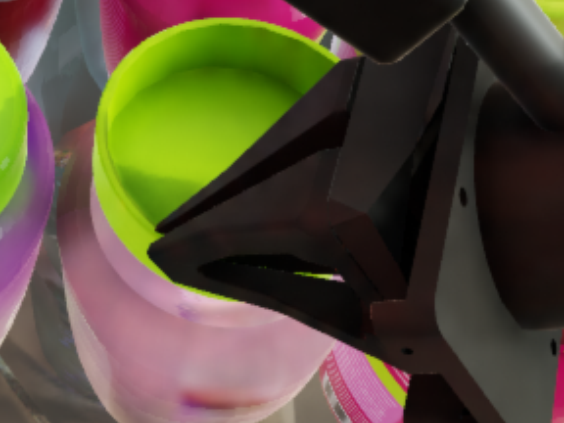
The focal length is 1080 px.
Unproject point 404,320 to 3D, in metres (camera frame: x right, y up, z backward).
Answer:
(0.023, -0.020, -0.199)

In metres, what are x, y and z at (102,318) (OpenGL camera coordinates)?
(-0.058, -0.034, -0.345)

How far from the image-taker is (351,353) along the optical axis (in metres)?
0.412

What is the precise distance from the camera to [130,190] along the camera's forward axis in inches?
12.65

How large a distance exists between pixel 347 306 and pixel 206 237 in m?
0.040

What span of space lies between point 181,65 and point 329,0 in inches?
6.67

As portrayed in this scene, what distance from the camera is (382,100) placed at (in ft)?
0.784

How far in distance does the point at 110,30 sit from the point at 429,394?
0.260 m

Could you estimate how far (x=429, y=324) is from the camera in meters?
0.197

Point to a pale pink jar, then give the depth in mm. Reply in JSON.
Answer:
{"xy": [202, 388], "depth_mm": 346}

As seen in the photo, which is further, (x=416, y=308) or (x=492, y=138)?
(x=492, y=138)

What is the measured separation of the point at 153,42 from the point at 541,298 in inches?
6.01

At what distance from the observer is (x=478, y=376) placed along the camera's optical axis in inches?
8.26

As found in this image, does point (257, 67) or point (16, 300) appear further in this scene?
point (16, 300)

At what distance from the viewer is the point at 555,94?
0.675 feet

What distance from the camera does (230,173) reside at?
0.270 m

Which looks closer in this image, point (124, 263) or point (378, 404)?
point (124, 263)

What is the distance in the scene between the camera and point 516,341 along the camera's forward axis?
230 millimetres
